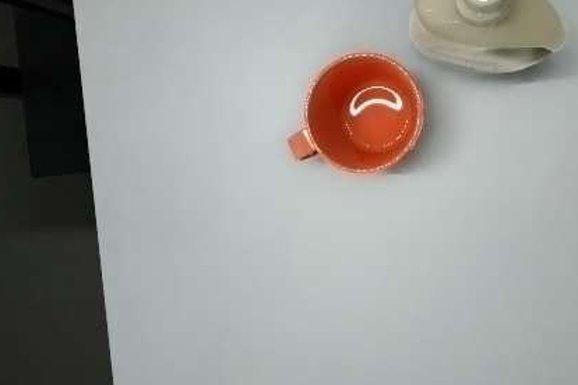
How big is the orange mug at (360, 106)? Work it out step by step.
Real span ≈ 5.8 cm
Endpoints: (347, 171), (371, 53)
Apparent span = √((371 − 347)² + (171 − 53)²) = 120 px
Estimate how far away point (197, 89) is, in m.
0.265
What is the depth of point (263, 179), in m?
0.250
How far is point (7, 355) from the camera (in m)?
1.383
